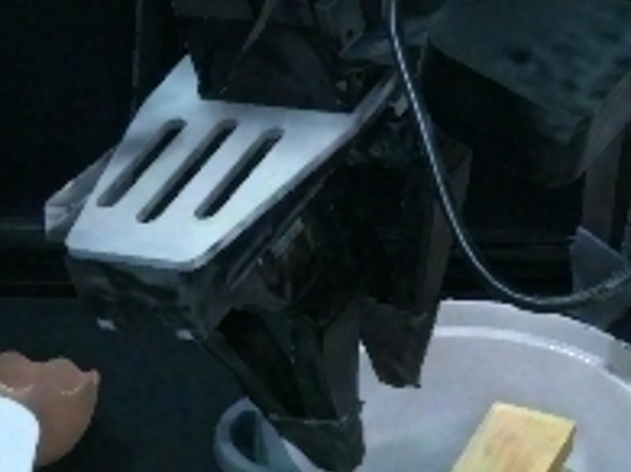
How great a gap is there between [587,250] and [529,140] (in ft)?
0.678

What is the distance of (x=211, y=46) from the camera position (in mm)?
1123

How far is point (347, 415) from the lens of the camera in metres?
1.168

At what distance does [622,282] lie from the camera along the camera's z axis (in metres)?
1.033

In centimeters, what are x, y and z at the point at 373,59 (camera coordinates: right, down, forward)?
(1.4, -4.4, 109.4)

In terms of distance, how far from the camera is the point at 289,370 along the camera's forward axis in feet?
3.852

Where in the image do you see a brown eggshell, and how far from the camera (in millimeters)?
[27, 386], 1334 millimeters

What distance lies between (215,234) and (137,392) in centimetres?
27.9

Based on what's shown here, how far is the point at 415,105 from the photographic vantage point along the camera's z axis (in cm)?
106.6

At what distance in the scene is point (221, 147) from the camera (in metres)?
1.121

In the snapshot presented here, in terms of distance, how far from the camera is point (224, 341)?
1156mm

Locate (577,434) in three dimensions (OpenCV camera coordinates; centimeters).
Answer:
(7.8, 5.9, 131.3)

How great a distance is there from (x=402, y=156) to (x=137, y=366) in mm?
230

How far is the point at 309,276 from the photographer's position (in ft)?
3.719
